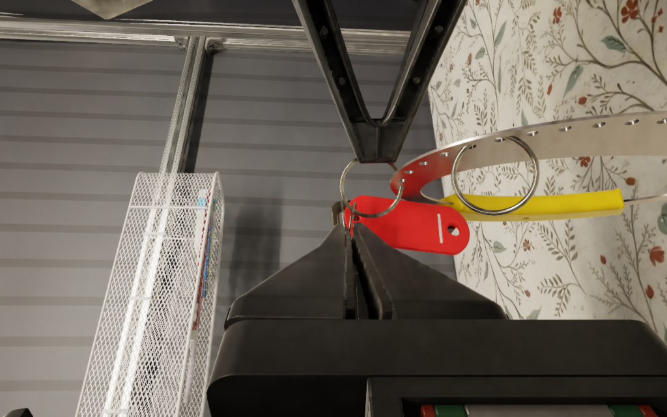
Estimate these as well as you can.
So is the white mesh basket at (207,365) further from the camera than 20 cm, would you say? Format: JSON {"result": true}
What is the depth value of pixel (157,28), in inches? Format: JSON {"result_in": 31.1}
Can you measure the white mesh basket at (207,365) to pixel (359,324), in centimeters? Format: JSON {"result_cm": 52.9}
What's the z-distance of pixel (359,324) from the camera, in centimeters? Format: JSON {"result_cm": 6.4}
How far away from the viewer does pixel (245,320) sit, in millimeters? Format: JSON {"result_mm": 65}
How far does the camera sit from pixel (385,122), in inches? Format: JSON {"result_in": 5.5}
